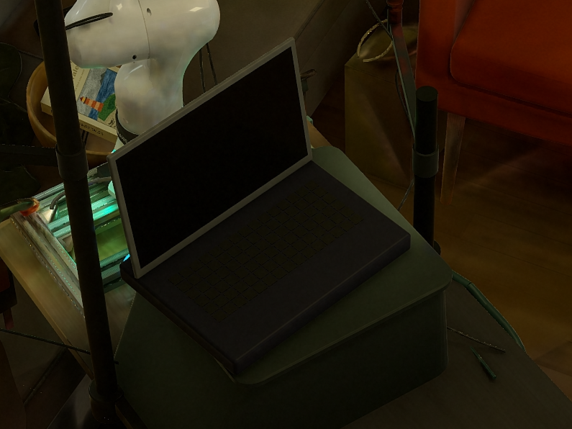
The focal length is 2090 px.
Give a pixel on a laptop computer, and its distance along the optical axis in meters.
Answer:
(250, 170), 3.223 meters

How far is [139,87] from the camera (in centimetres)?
339.3

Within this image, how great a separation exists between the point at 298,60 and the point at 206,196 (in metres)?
1.248

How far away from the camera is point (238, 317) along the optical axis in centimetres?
310.0

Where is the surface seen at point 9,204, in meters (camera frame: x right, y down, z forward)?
(-0.466, -0.018, 3.524)

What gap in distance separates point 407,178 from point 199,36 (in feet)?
4.497

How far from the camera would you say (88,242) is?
305.4 centimetres

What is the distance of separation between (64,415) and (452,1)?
1.130 meters

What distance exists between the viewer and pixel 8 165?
4062mm

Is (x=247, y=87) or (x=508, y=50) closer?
(x=247, y=87)

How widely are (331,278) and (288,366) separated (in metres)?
0.156

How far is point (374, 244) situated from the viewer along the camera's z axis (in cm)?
318.9

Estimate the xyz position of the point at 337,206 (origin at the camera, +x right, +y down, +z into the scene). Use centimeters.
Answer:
(8.0, -1.2, 324.4)

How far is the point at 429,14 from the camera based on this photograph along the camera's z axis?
420.6 centimetres

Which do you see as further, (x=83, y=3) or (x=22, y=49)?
(x=22, y=49)

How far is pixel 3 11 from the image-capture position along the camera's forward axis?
4.384 metres

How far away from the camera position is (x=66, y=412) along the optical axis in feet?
12.757

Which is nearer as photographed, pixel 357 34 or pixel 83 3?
pixel 83 3
